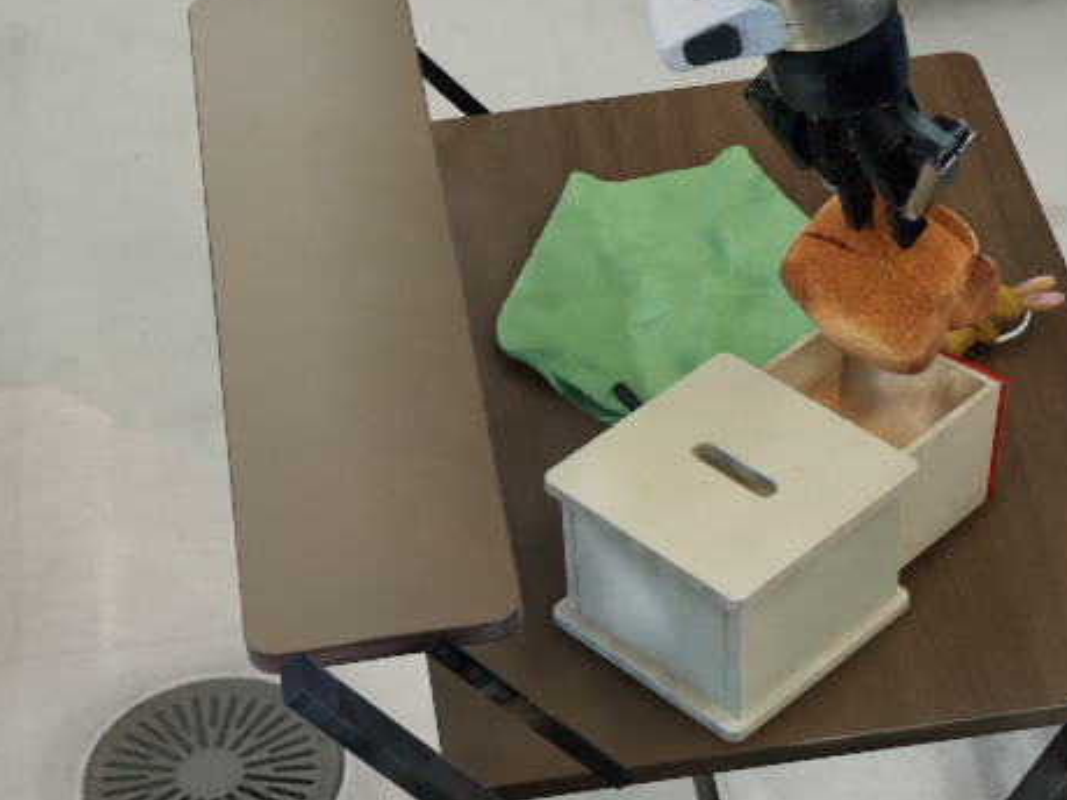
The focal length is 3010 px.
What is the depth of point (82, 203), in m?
3.280
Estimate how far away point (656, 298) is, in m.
1.945
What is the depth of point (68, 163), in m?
3.337
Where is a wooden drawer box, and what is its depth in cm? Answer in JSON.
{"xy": [772, 587], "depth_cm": 161.1}
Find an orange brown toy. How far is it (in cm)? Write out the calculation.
Pixel: (840, 268)
Opposite edges: (826, 339), (952, 213)
Size in the image = √((952 − 826)² + (339 − 213)²) = 178 px
Physical size ≈ 10.5 cm
Depth = focal length × physical size ÷ size in the image = 3010 × 10.5 ÷ 178 = 177.6 cm
